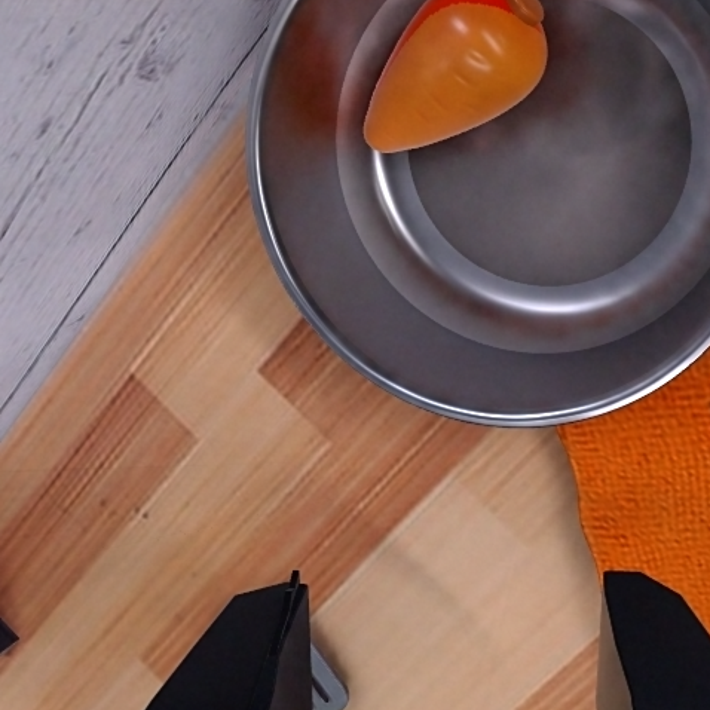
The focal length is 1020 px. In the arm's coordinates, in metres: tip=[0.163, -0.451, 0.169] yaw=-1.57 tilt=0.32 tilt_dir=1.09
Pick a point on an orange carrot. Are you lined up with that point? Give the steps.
Orange carrot: at (452, 49)
Where the gripper would land: (589, 411)
Gap right in the picture ≈ -0.028 m
Gap up in the picture ≈ 0.091 m
Picture right, in the arm's axes = (cos(yaw), sin(yaw)) = (cos(-1.57), sin(-1.57)) = (0.001, -1.000)
Picture up, in the arm's axes = (-sin(yaw), cos(yaw)) = (1.000, 0.001)
Move = gap right · picture right + gap up · picture up = -0.028 · (0.001, -1.000) + 0.091 · (1.000, 0.001) = (0.091, 0.028) m
Target = tip + move = (0.163, -0.451) + (0.091, 0.028) = (0.254, -0.423) m
Length of the move = √(0.091² + 0.028²) = 0.095 m
Lined up (within 0.02 m)? 0.095 ≥ 0.02, so no
